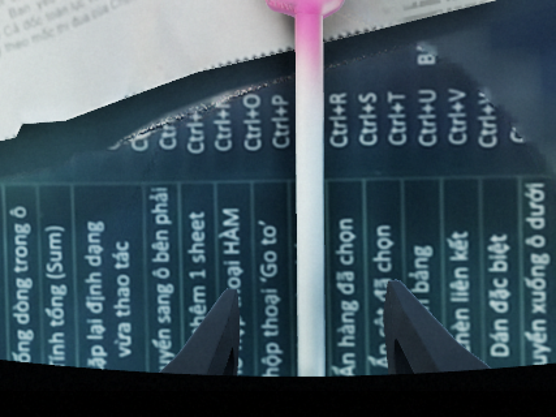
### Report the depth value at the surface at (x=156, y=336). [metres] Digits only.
0.171

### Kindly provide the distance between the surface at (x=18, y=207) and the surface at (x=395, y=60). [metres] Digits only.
0.134

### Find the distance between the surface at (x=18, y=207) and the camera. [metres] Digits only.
0.175

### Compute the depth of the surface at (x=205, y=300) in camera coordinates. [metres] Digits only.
0.169

